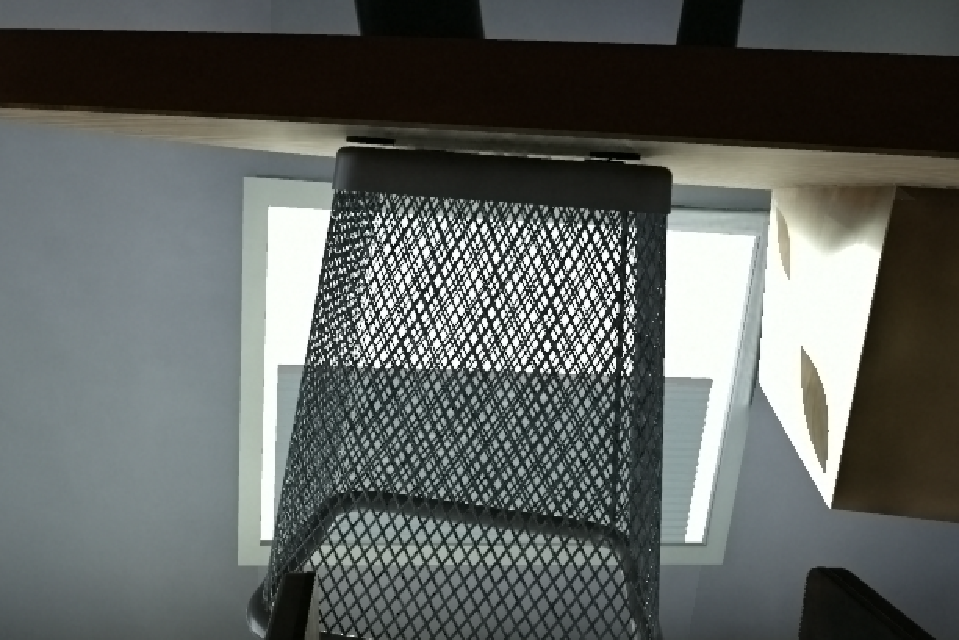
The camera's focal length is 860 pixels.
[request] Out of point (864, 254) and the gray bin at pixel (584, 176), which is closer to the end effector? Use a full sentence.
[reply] Of point (864, 254) and the gray bin, the manipulator's fingertips sit nearer to the gray bin.
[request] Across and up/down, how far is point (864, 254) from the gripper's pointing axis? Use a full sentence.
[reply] To line the gripper up with point (864, 254) in its own frame, it should move 0.127 m to the right and 0.056 m up.
